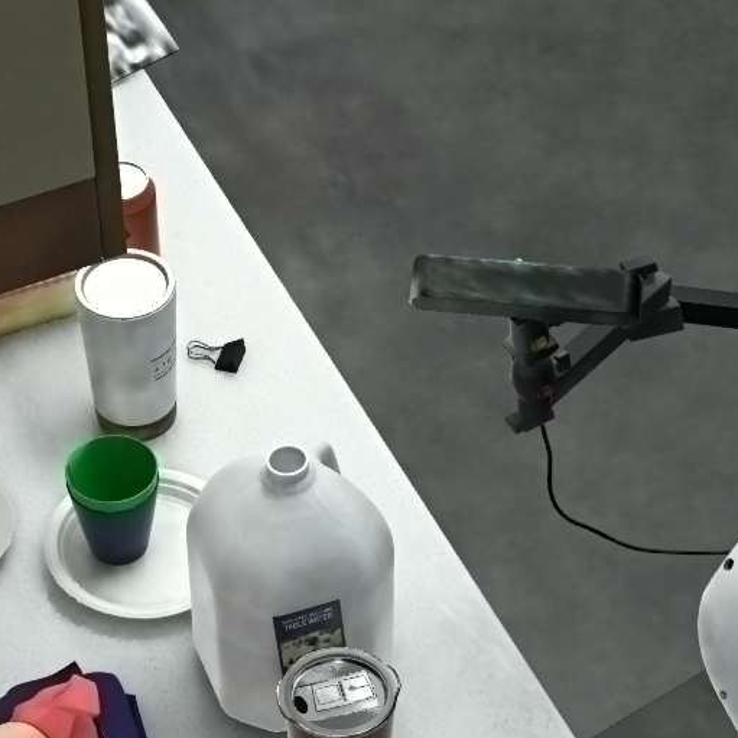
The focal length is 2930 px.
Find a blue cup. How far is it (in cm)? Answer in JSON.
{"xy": [98, 527], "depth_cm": 247.2}
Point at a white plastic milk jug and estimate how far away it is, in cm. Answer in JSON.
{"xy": [299, 574], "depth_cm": 225.9}
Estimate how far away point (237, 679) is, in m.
2.349
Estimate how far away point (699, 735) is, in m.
2.541
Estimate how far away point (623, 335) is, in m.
2.382
